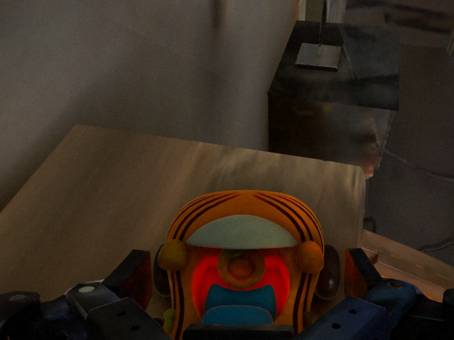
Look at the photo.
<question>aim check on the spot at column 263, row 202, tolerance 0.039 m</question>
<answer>yes</answer>
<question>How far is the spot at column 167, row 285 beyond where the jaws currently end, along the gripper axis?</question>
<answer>Approximately 0.017 m.</answer>
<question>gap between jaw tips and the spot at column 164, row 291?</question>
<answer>I'd put it at 0.055 m.</answer>
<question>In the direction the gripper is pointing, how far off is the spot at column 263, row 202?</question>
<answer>Approximately 0.016 m.</answer>
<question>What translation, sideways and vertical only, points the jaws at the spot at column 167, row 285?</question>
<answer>Shift 0.043 m to the left and 0.021 m down.</answer>
